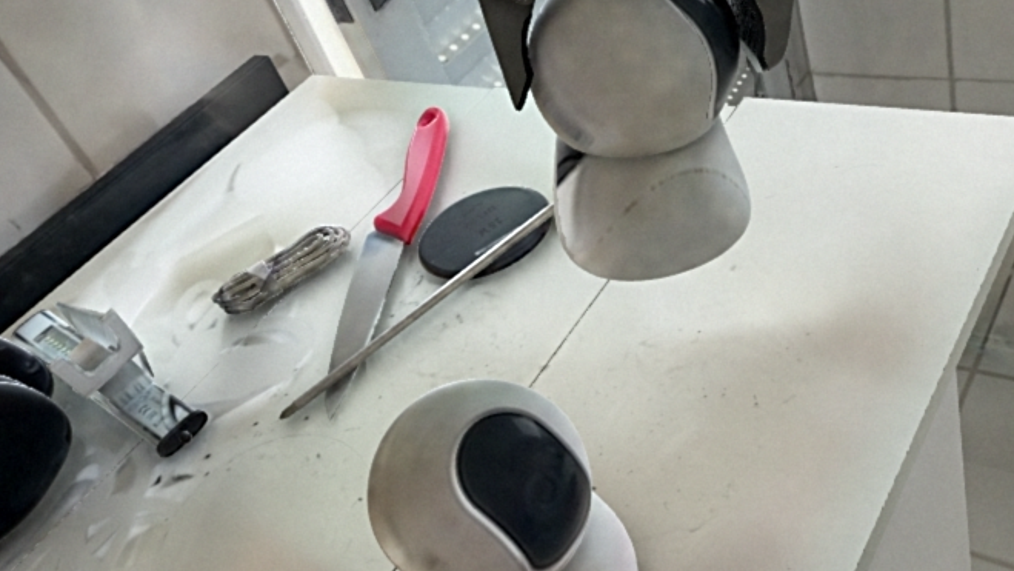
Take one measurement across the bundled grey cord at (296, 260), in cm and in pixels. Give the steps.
Actual size ~ 9.3 cm
Edge pixels: (220, 306), (349, 229)
Apparent size = sqrt((349 - 220)**2 + (306 - 229)**2) = 150 px
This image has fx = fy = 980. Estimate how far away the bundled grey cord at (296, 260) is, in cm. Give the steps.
Distance = focal length * actual size / apparent size = 980 * 9.3 / 150 = 60.8 cm
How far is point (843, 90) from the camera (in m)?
1.813
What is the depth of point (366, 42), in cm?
91.4
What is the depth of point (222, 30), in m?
0.834
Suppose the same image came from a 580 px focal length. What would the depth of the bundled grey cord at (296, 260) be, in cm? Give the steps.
Distance = focal length * actual size / apparent size = 580 * 9.3 / 150 = 36.0 cm
